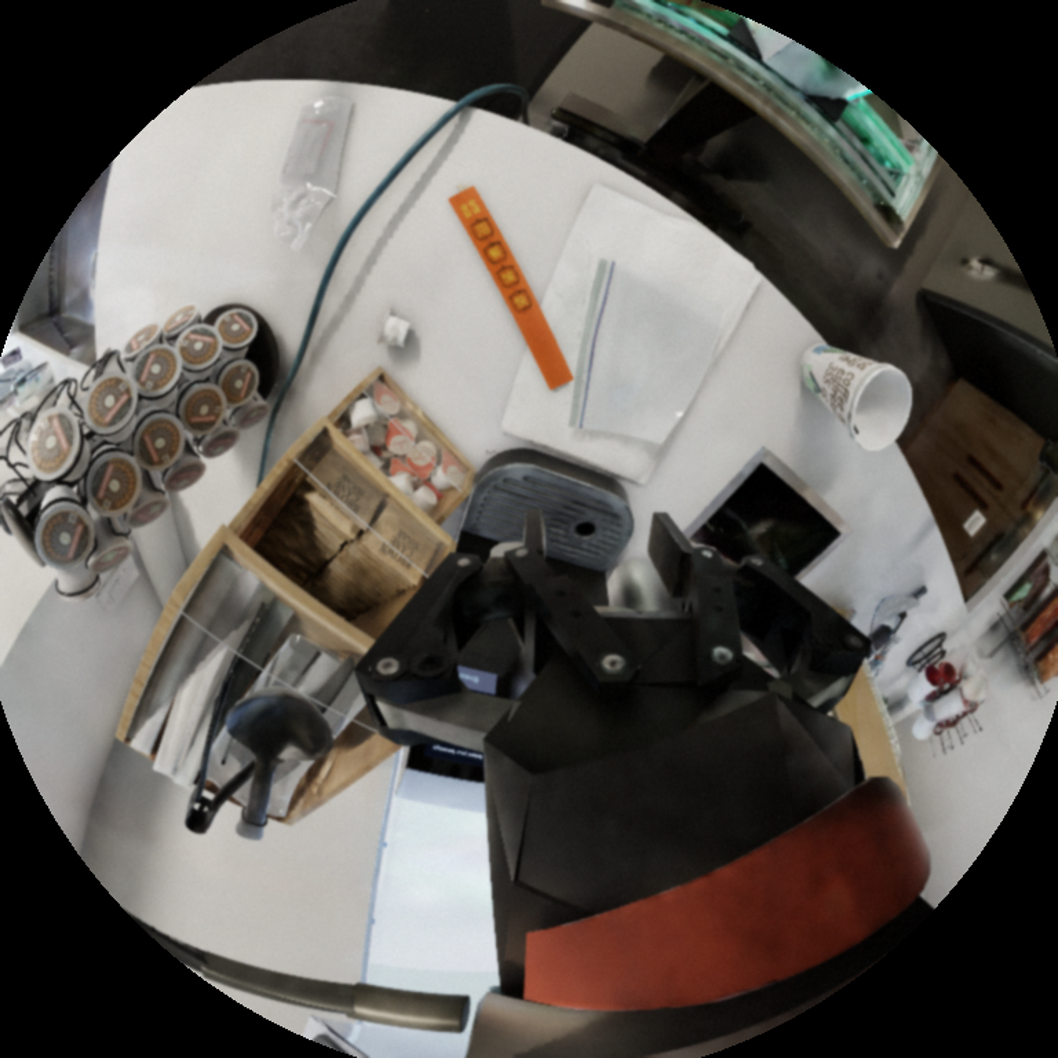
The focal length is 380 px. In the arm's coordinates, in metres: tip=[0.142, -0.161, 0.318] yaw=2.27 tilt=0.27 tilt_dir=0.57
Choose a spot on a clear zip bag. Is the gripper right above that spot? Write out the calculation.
Clear zip bag: at (672, 327)
Going straight down, the gripper lands at: (568, 366)
Offset right in the picture ≈ 0.098 m
Offset up in the picture ≈ 0.055 m
Picture right, in the arm's axes = (cos(yaw), sin(yaw)) = (cos(2.27), sin(2.27)) = (-0.644, 0.765)
Picture up, in the arm's axes = (-sin(yaw), cos(yaw)) = (-0.765, -0.644)
Move = offset right × picture right + offset up × picture up = 0.098 × (-0.644, 0.765) + 0.055 × (-0.765, -0.644) = (-0.105, 0.040) m
Target = tip + move = (0.142, -0.161) + (-0.105, 0.040) = (0.037, -0.121) m
Length of the move = √((-0.105)² + 0.040²) = 0.112 m
Lined up (within 0.02 m)? 0.112 ≥ 0.02, so no
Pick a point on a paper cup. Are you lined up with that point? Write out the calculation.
Paper cup: at (880, 415)
Going straight down, the gripper lands at: (568, 366)
Offset right in the picture ≈ 0.332 m
Offset up in the picture ≈ 0.031 m (measured parallel to the ground, though from here the point appears below the landing spot)
Picture right, in the arm's axes = (cos(yaw), sin(yaw)) = (cos(2.27), sin(2.27)) = (-0.644, 0.765)
Picture up, in the arm's axes = (-sin(yaw), cos(yaw)) = (-0.765, -0.644)
Move = offset right × picture right + offset up × picture up = 0.332 × (-0.644, 0.765) + 0.031 × (-0.765, -0.644) = (-0.238, 0.234) m
Target = tip + move = (0.142, -0.161) + (-0.238, 0.234) = (-0.096, 0.073) m
Length of the move = √((-0.238)² + 0.234²) = 0.334 m
Lined up (within 0.02 m)? 0.334 ≥ 0.02, so no
